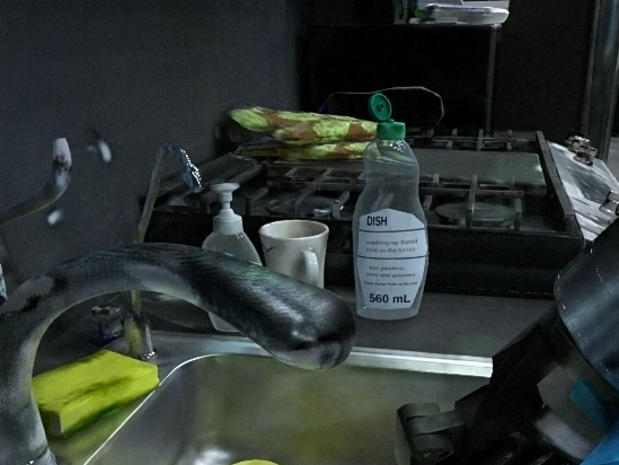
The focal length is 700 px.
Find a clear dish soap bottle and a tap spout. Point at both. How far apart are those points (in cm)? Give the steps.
Clear dish soap bottle: at (380, 207), depth ≈ 76.3 cm
Tap spout: at (261, 299), depth ≈ 35.9 cm
Offset in the image plane ≈ 13.7 cm
Depth offset = 76.3 − 35.9 = 40.4 cm
Total distance = √(offset in the image plane² + depth offset²) = √(13.7² + 40.4²) = 42.7 cm
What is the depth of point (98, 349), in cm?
74.8
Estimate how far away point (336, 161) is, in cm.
118.6
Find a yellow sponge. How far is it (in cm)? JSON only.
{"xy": [105, 386], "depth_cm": 61.1}
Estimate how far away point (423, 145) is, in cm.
156.7
